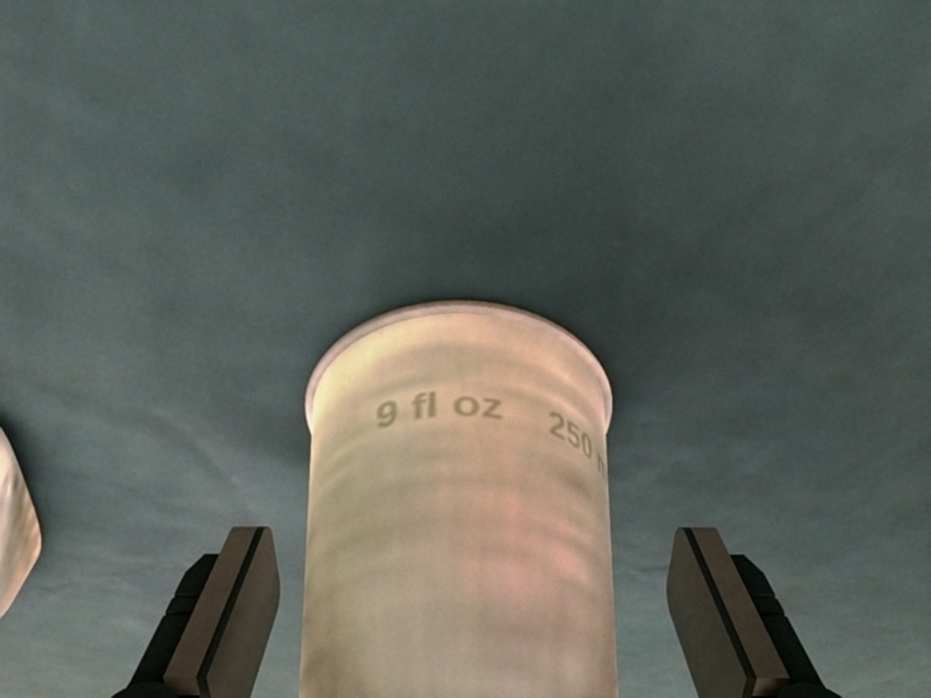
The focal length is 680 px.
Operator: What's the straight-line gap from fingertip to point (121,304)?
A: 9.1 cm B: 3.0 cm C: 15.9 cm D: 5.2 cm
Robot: A: 9.1 cm
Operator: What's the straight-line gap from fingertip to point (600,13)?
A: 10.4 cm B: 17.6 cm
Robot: A: 10.4 cm
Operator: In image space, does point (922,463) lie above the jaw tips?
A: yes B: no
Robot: A: yes
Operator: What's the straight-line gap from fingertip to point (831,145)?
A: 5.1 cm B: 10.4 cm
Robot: B: 10.4 cm
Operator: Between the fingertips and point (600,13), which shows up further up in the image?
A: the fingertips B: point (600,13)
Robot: B: point (600,13)
